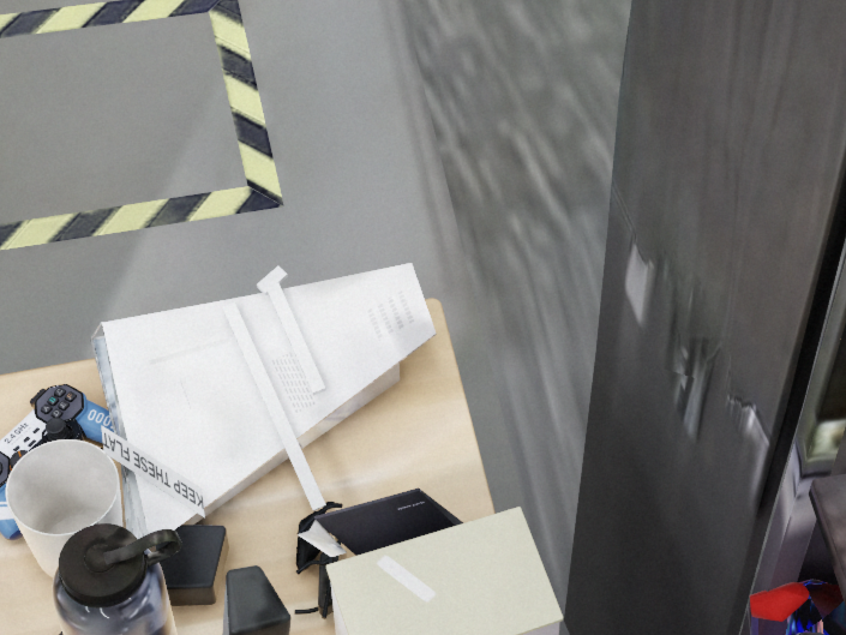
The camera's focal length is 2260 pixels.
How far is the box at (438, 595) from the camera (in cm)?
193.1
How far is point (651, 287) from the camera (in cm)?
234.8
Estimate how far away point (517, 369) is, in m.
3.492
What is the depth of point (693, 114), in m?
2.076
